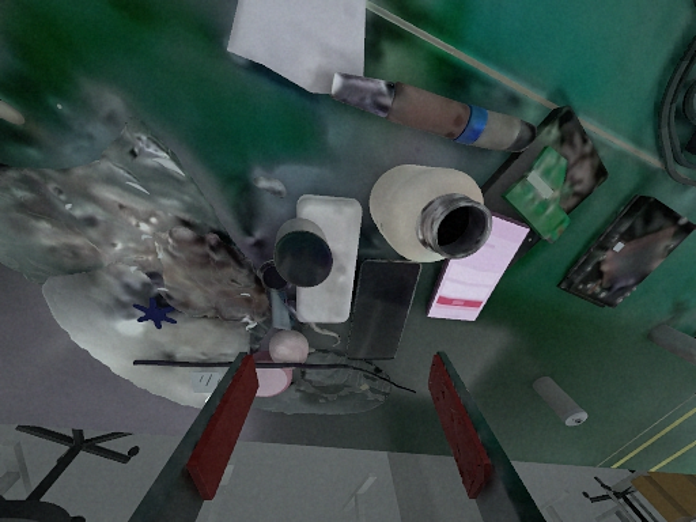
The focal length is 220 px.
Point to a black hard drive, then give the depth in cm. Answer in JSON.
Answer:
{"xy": [579, 152], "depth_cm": 23.2}

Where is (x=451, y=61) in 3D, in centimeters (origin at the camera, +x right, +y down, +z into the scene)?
(9.4, -18.0, 20.1)

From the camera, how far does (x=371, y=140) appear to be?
0.222 m

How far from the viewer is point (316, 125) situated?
0.212 metres

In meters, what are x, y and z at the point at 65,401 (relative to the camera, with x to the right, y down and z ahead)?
(-0.413, 0.206, 0.326)

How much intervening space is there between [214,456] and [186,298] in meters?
0.210

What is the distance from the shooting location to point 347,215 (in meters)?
0.218

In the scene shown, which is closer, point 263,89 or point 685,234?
point 263,89

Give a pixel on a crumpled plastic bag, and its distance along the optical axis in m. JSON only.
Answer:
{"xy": [166, 276], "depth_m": 0.228}

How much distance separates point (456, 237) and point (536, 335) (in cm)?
30.5

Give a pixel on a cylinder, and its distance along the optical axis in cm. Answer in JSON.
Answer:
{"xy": [307, 258], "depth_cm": 19.2}

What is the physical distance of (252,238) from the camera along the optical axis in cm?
25.1

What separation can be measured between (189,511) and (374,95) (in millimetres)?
255

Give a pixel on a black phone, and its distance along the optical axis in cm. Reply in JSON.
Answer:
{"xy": [386, 301], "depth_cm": 29.3}

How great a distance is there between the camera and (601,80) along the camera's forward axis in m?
0.219

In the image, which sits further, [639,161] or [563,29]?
[639,161]

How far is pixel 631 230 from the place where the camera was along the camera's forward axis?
27.8 centimetres

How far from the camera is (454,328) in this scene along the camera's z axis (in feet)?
1.111

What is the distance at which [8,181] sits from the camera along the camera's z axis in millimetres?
191

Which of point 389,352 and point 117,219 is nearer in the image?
point 117,219

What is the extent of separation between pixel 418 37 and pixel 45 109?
32.3 centimetres
